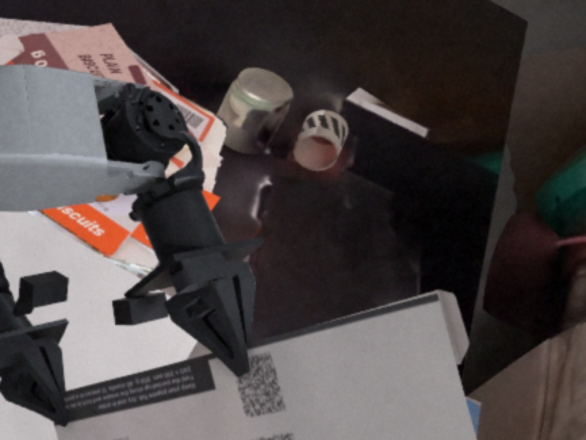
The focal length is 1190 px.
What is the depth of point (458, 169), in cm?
246.1
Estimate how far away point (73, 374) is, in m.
1.498
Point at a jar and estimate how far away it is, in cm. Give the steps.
Pixel: (249, 100)
Opposite edges: (231, 147), (273, 73)
Size in pixels = sqrt((273 - 231)**2 + (147 - 73)**2) = 85 px
Actual size ~ 15.8 cm
Distance from the camera = focal length * actual size / size in pixels = 1190 * 15.8 / 85 = 221.2 cm
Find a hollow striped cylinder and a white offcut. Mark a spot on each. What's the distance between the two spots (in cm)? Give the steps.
Hollow striped cylinder: at (326, 156), depth ~ 229.5 cm
White offcut: at (368, 100), depth ~ 248.3 cm
Offset in the image plane ~ 17.8 cm
Depth offset = 248.3 - 229.5 = 18.8 cm
Total distance = sqrt(offset in the image plane**2 + depth offset**2) = sqrt(17.8**2 + 18.8**2) = 25.9 cm
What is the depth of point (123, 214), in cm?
182.8
